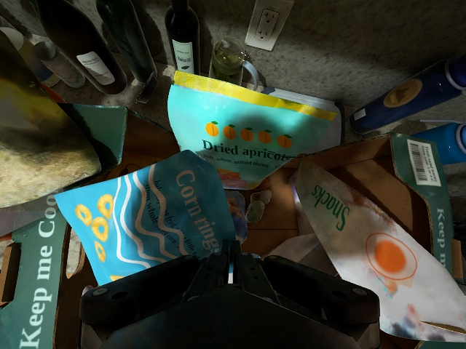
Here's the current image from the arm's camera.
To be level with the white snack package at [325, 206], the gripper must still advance 0.098 m.
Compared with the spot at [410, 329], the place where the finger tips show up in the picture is higher.
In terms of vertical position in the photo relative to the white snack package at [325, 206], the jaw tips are further down.
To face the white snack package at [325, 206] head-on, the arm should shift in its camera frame up.
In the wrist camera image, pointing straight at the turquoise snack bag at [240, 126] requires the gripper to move up.
